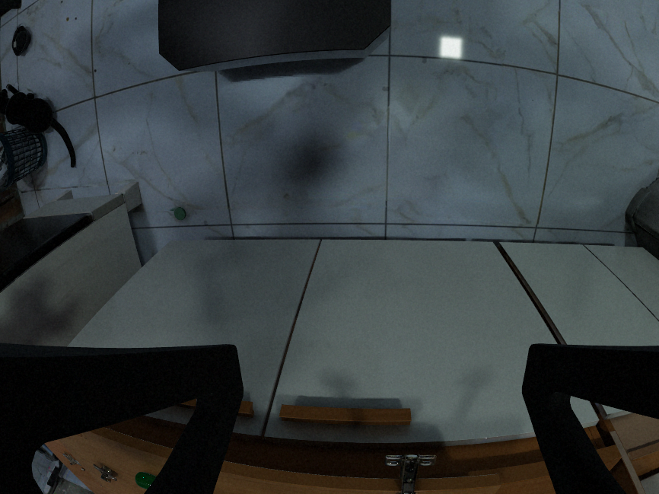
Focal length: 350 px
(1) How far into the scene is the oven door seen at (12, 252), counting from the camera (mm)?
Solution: roughly 717 mm
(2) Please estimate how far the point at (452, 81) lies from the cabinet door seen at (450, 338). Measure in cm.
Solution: roughly 77.8 cm
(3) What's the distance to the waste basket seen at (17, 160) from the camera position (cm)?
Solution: roughly 100.9 cm
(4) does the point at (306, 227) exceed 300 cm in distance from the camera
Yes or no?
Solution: no
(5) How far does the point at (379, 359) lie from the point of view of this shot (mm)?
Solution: roughly 563 mm
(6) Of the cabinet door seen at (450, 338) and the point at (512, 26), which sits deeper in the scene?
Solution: the point at (512, 26)
